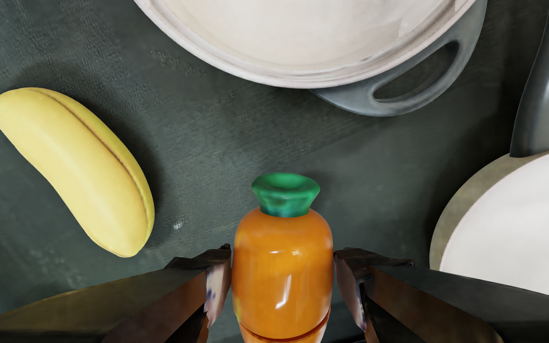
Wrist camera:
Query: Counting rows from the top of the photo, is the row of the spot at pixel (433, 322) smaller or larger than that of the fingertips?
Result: larger
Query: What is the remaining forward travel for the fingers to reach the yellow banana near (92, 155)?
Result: 0.7 inches
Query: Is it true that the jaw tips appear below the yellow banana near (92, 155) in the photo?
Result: yes
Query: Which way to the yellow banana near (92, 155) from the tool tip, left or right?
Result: left
